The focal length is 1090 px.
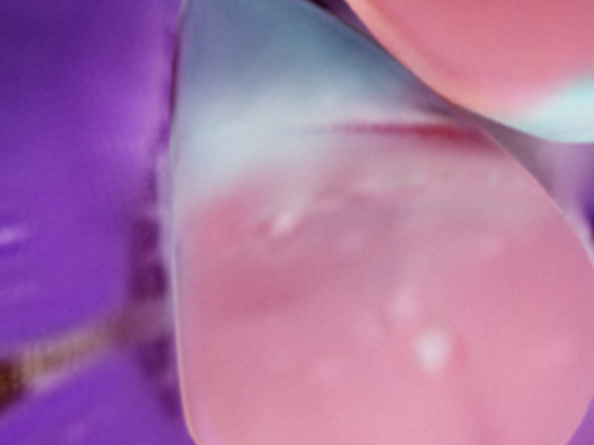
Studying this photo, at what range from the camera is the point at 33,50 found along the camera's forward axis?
6.78 inches

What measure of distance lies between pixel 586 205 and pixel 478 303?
54mm

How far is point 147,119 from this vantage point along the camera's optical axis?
19.3cm

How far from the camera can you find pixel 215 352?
0.161 meters

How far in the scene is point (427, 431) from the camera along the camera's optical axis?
151mm

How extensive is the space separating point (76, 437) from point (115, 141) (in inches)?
1.98

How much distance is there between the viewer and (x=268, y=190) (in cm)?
15.4

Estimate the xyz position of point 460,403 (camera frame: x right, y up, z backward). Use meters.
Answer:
(0.022, -0.025, -0.150)

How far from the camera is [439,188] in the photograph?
0.501 ft

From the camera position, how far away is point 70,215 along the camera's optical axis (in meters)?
0.186

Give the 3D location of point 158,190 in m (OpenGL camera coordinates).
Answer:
(-0.025, 0.006, -0.197)

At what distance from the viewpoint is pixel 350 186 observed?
15.1 centimetres

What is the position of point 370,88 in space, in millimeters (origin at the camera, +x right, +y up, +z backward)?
(11, 19, -158)

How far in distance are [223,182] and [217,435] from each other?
3.8cm

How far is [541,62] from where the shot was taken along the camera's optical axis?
150 mm
